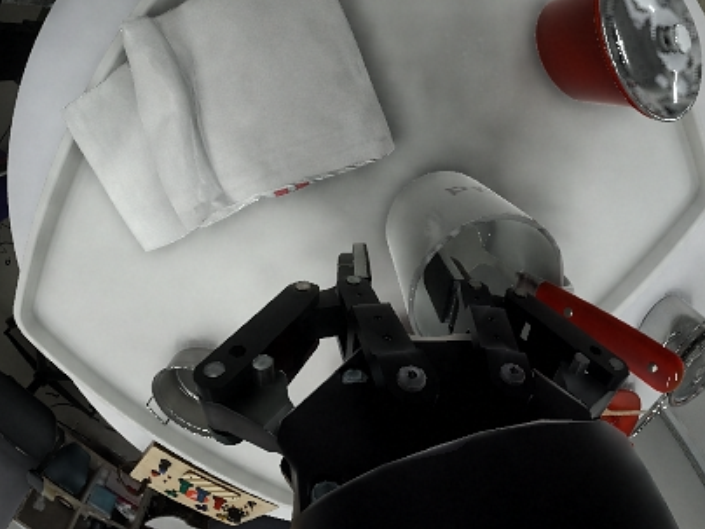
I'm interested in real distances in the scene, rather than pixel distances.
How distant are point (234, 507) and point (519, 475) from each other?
1.698 ft

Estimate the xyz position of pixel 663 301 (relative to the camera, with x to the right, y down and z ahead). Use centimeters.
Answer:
(35.3, 3.9, 27.2)

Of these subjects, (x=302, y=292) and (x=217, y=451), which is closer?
(x=302, y=292)

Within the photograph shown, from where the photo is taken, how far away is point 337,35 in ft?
0.53

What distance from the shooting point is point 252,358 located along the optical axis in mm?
85

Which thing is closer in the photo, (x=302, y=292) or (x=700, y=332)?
(x=302, y=292)

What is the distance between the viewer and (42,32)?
0.16 meters

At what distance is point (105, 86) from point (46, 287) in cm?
23.5

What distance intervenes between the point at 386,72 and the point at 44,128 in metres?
0.29

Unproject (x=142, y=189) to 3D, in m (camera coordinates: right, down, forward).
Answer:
(-0.155, -0.056, 0.215)

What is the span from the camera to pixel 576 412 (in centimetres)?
7.2

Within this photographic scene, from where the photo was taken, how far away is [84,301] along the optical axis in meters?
0.27

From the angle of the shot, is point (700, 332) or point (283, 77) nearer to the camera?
point (283, 77)

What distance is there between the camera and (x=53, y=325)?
0.919 ft

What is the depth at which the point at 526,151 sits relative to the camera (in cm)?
21.5

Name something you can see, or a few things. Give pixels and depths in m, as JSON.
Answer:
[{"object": "white furniture", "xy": [163, 521], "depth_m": 1.235}, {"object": "wooden busy board", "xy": [168, 463], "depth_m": 0.339}, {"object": "folded white cloth", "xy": [274, 68], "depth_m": 0.169}, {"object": "pot lid", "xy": [653, 79], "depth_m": 0.109}, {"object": "red cup", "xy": [561, 23], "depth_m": 0.142}]

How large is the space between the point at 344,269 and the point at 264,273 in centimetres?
12.7

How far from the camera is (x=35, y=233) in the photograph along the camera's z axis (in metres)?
0.21
